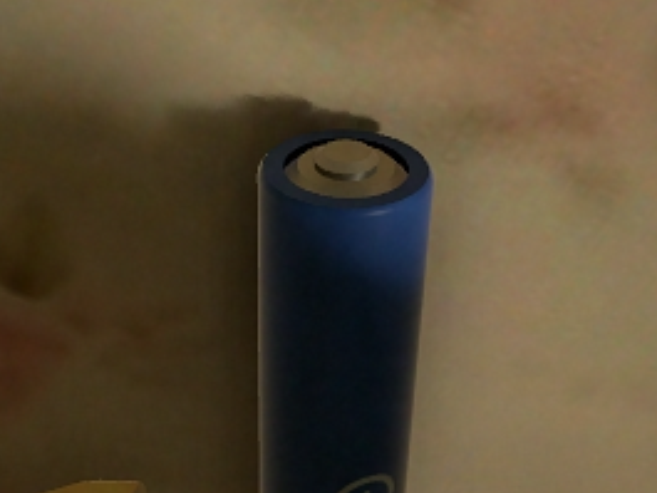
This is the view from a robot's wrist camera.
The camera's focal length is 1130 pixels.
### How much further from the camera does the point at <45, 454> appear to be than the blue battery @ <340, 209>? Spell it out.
Thirty-four millimetres.

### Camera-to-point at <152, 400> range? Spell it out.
One hundred fourteen millimetres.

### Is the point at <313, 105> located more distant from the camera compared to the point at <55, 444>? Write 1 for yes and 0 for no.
0

